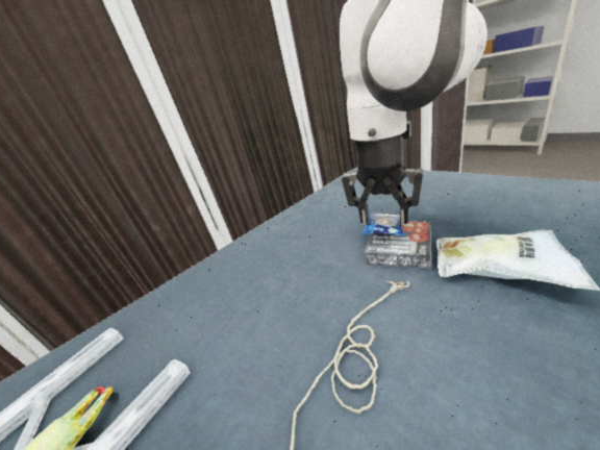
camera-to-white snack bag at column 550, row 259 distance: 12.8 in
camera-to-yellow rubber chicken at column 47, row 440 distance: 11.7 in
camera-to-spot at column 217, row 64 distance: 37.0 in
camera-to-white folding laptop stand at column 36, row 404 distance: 15.1 in
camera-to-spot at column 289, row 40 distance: 43.8 in
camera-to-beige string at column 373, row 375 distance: 11.7 in
